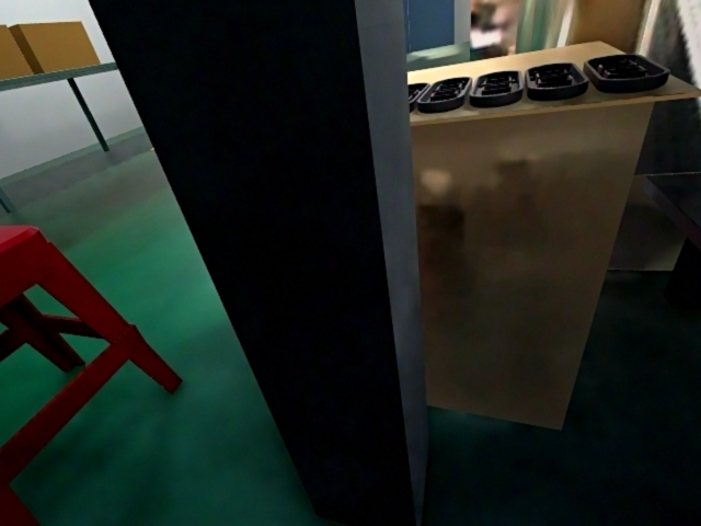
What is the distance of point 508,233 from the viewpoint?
40.5cm

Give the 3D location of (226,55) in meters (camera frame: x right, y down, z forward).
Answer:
(-0.063, -0.104, 0.174)

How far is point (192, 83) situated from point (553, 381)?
0.55 metres

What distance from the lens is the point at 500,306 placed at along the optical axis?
46.3 centimetres

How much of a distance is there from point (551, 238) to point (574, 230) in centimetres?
2.1

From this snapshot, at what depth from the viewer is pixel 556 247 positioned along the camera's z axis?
1.308 feet

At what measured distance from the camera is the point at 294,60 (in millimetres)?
168

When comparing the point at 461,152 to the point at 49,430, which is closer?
the point at 461,152

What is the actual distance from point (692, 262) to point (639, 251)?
13.8 cm

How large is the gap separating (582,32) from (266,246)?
2.211 ft

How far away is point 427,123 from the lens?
0.35m

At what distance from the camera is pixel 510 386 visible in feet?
1.76

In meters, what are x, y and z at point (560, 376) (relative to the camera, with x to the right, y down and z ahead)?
(0.281, 0.153, 0.499)

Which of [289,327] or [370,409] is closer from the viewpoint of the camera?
[289,327]

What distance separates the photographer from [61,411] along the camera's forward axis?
516 millimetres

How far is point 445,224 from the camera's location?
1.377ft

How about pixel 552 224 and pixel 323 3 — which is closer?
pixel 323 3
